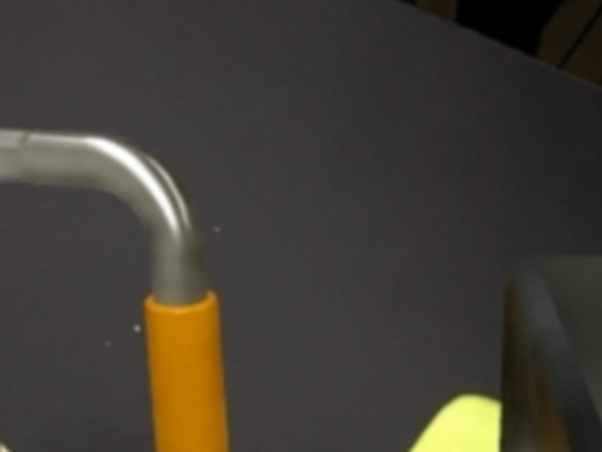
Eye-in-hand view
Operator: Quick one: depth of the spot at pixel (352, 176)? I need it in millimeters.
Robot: 403 millimetres
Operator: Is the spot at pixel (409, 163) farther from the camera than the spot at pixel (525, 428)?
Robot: yes
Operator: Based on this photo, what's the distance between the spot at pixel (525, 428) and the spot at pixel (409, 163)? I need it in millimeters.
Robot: 325 millimetres
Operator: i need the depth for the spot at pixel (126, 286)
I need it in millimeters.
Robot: 385 millimetres
